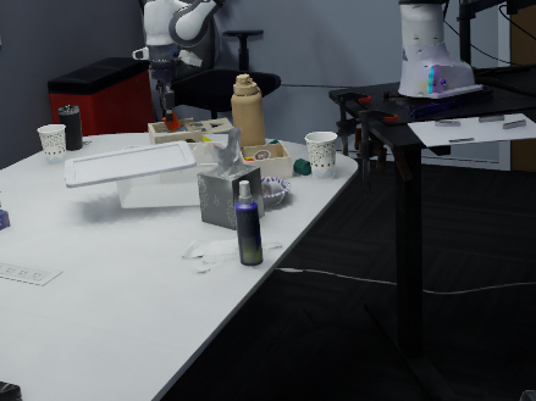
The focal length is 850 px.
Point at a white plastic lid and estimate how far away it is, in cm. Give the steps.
Pixel: (128, 166)
Endpoints: (64, 174), (192, 153)
Span in pixels = sqrt((192 - 64)**2 + (174 - 153)**2) = 130 px
True span ~ 34.1 cm
Depth = focal length * true span / span in pixels = 850 * 34.1 / 130 = 223.0 cm
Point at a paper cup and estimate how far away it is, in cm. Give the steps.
Pixel: (322, 146)
Endpoints: (321, 131), (321, 178)
Span in pixels = 178 - 131 = 47 px
True span ~ 13.4 cm
Depth = focal length * true span / span in pixels = 850 * 13.4 / 47 = 242.3 cm
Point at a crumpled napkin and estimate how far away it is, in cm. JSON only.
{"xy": [219, 250], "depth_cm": 192.0}
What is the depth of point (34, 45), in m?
4.192
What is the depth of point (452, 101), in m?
2.299
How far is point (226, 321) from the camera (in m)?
1.652
